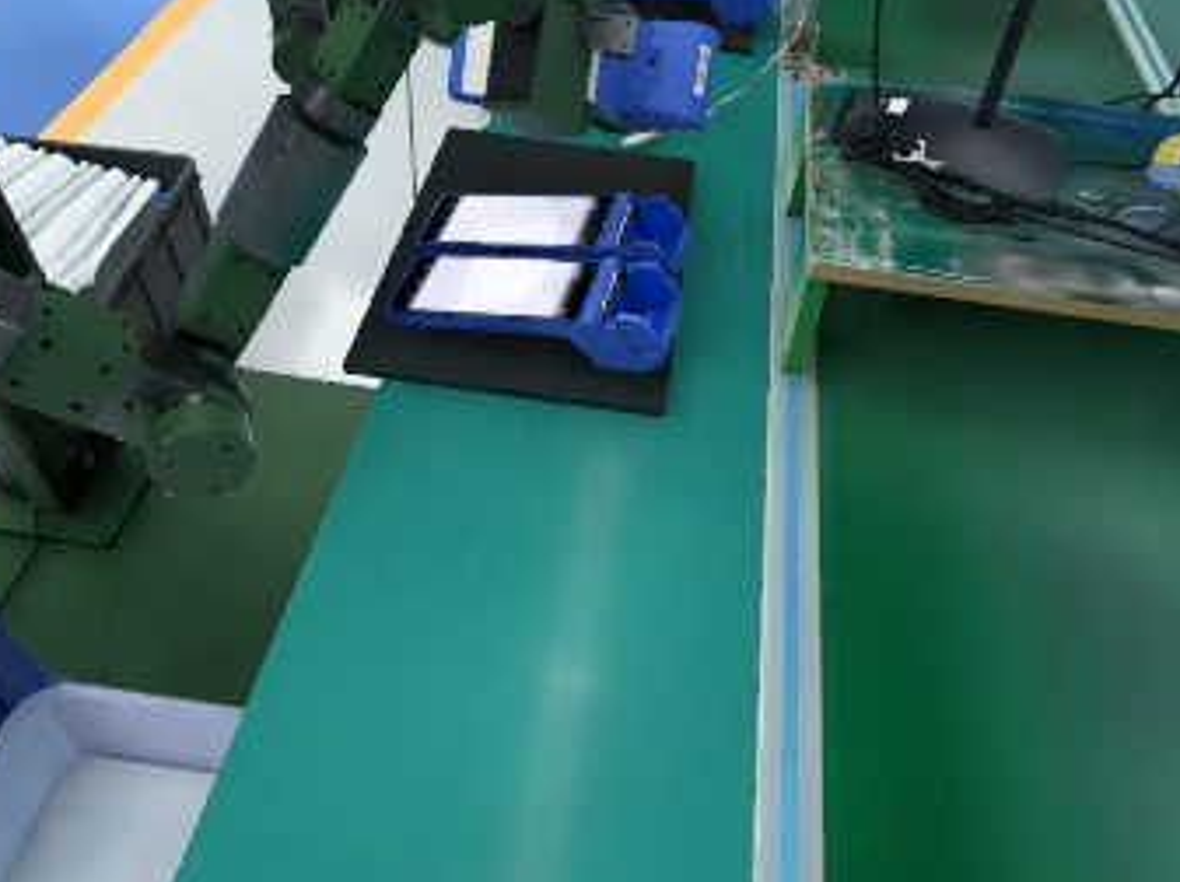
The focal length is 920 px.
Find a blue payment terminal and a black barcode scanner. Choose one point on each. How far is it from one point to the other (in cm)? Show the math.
Blue payment terminal: at (618, 225), depth ≈ 75.7 cm
Black barcode scanner: at (950, 134), depth ≈ 75.1 cm
Gap across the image ≈ 28.1 cm
Depth gap = 75.7 - 75.1 = 0.6 cm
Distance = √(gap across the image² + depth gap²) = √(28.1² + 0.6²) = 28.1 cm
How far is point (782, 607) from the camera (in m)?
0.608
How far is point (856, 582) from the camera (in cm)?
63.3
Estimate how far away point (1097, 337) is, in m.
0.820
